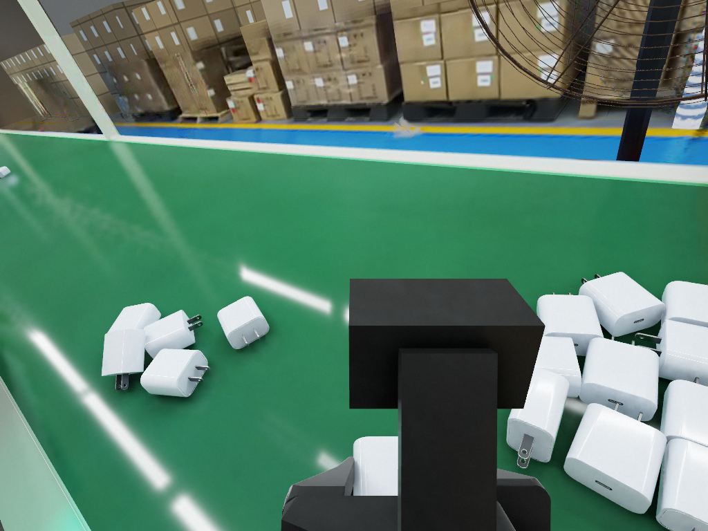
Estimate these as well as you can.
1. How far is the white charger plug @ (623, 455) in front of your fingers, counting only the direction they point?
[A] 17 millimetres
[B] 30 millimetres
[A]
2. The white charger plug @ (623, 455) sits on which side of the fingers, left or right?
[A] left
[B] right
[B]
